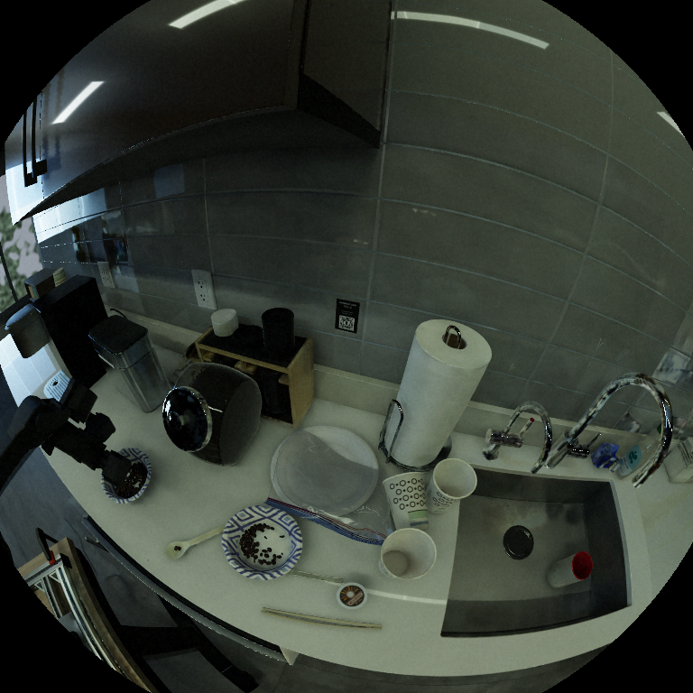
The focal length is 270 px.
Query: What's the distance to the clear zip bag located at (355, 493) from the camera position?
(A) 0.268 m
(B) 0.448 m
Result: B
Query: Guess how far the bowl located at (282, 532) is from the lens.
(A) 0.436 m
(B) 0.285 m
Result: A
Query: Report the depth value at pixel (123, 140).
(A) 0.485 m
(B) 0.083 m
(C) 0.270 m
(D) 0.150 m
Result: D
